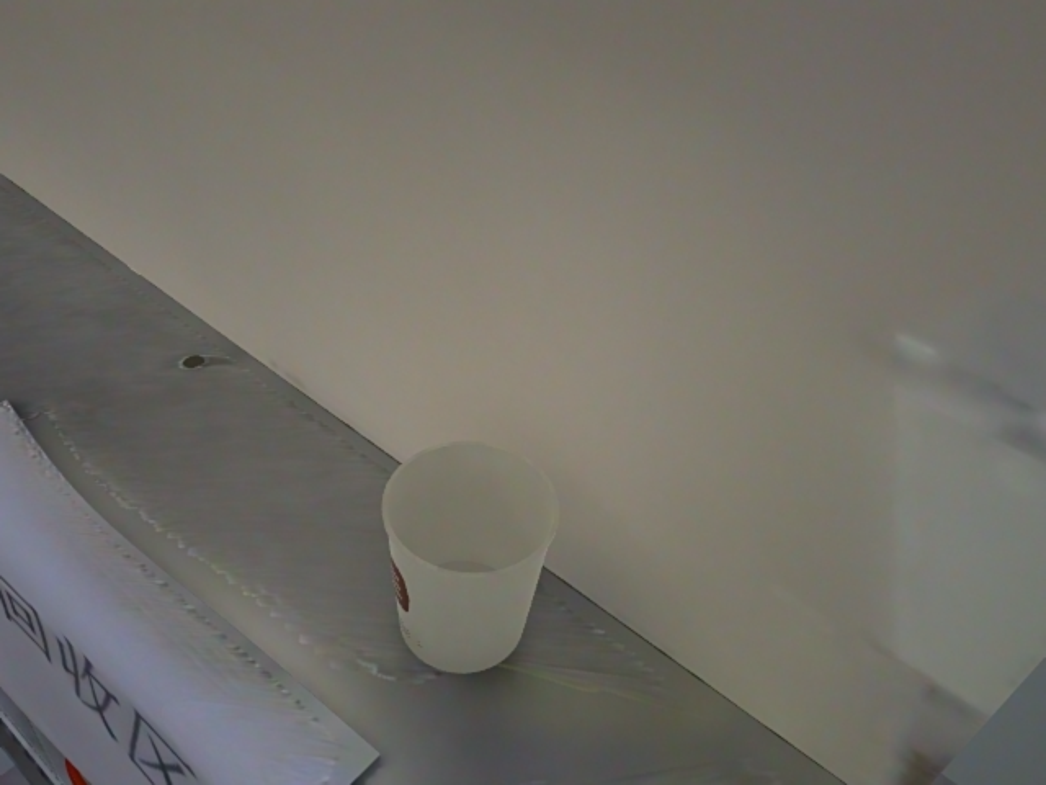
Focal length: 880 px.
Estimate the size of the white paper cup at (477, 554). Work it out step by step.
Physical size ≈ 9.9 cm
Endpoints: (459, 441), (495, 663)
Apparent size = √((495 - 459)² + (663 - 441)²) = 225 px
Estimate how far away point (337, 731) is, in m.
0.359
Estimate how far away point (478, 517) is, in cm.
40.9
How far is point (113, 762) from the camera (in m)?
0.444
